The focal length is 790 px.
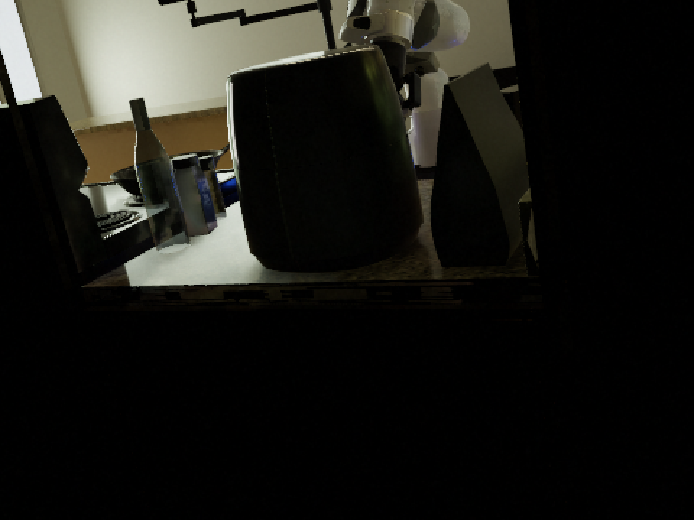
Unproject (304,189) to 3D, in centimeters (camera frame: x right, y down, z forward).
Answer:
(-6.3, -10.4, 115.8)

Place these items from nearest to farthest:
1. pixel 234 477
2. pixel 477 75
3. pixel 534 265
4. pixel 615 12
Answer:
1. pixel 615 12
2. pixel 534 265
3. pixel 477 75
4. pixel 234 477

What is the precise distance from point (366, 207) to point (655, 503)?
0.571 metres

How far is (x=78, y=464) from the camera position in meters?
1.589

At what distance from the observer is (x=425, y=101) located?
6.519 ft

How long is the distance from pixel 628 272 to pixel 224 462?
764mm

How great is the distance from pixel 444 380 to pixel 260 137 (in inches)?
17.59

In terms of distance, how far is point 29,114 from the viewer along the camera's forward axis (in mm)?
1304

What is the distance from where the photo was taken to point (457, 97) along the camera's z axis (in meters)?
1.037

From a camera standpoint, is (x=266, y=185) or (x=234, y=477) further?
(x=234, y=477)

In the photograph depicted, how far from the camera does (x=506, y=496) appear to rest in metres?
1.160

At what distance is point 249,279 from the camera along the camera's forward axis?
125.3 cm

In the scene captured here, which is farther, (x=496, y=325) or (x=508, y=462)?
(x=508, y=462)

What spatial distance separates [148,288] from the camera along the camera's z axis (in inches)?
56.79

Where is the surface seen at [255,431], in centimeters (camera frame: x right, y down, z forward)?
(-15.5, 28.9, 132.0)

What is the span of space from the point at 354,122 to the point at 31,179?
58.6 centimetres

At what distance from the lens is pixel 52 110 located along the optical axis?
1.345 meters
